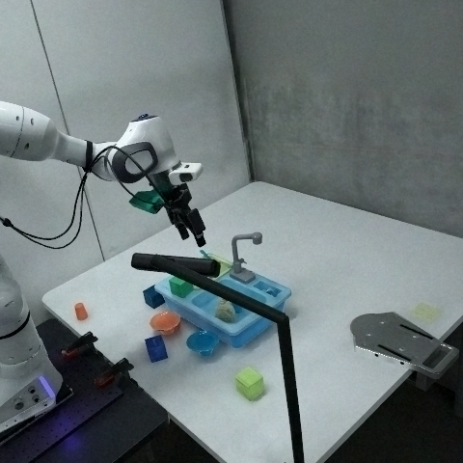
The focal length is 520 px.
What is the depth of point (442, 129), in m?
1.747
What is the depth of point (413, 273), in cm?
173.3
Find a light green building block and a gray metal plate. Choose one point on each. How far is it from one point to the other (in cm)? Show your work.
Light green building block: at (253, 380), depth ~ 137.6 cm
Gray metal plate: at (398, 347), depth ~ 142.9 cm
Difference across the image ~ 41.5 cm
Depth difference = 142.9 - 137.6 = 5.3 cm
Straight-line distance = sqrt(difference across the image**2 + depth difference**2) = sqrt(41.5**2 + 5.3**2) = 41.8 cm
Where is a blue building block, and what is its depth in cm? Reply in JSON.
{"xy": [156, 344], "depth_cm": 157.2}
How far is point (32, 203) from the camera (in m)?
1.895
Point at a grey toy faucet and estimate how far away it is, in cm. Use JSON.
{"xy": [257, 237], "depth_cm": 155.5}
